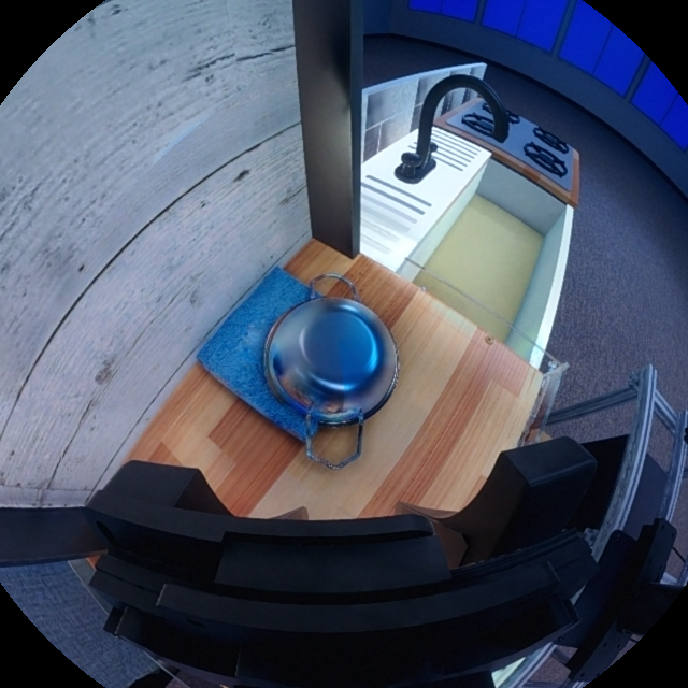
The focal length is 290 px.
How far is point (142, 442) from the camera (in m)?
0.181
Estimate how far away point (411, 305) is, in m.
0.229
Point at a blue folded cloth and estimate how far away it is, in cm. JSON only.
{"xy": [252, 325], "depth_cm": 21.0}
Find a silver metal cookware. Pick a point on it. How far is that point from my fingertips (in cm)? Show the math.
Where the fingertips would meet: pixel (351, 511), depth ≈ 13.8 cm
Silver metal cookware: pixel (334, 360), depth ≈ 17.3 cm
Forward = object depth − fingertip depth = 17.3 − 13.8 = 3.5 cm
Right of the fingertips ≈ -1.0 cm
Down from the fingertips ≈ -8.1 cm
Distance = √(forward² + right² + down²) = √(3.5² + (-1.0)² + (-8.1)²) = 8.9 cm
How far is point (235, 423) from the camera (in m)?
0.191
